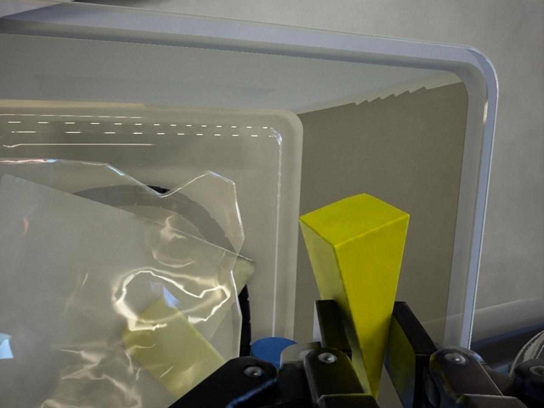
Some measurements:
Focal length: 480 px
Query: The point at x=534, y=398 is how far from the camera? Use a full sentence.
Result: The camera is separated from the point at x=534, y=398 by 110 millimetres.
Query: The yellow wedge near x=357, y=239 is how far from the camera? Use a full sentence.
Result: The camera is separated from the yellow wedge near x=357, y=239 by 141 millimetres.
Query: The point at x=513, y=132 is how far from the camera? Use a full sentence.
Result: The camera is separated from the point at x=513, y=132 by 322 millimetres.
Query: The point at x=374, y=286 is how far from the camera? Use a full sentence.
Result: The camera is separated from the point at x=374, y=286 by 147 millimetres.
Query: The point at x=515, y=113 is how far from the camera? Use a full sentence.
Result: The camera is separated from the point at x=515, y=113 by 320 millimetres.
Query: The point at x=369, y=300 is how far from the camera? Use a full sentence.
Result: The camera is separated from the point at x=369, y=300 by 148 millimetres.
Query: Find which of the point at x=485, y=35 and the point at x=462, y=375 lies farther from the camera. Use a full sentence.
Result: Between the point at x=485, y=35 and the point at x=462, y=375, the more distant from the lens is the point at x=485, y=35.
